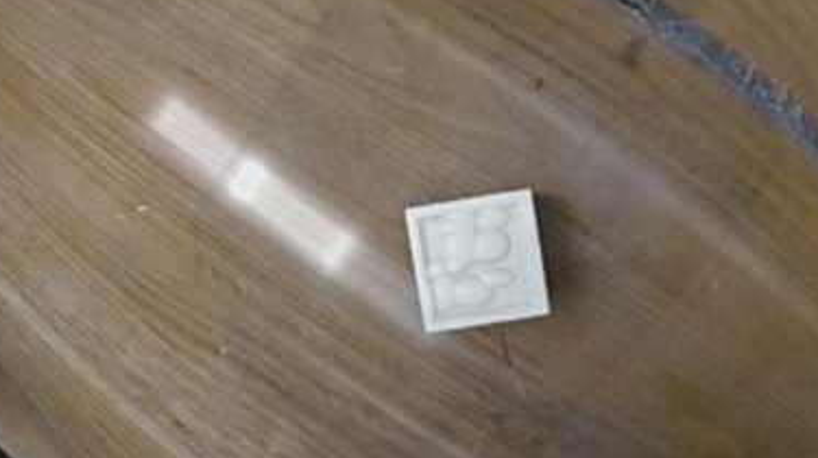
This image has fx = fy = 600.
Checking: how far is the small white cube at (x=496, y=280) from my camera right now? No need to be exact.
The depth is 25 centimeters.
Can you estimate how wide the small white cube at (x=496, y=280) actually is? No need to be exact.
Around 5 centimeters across.
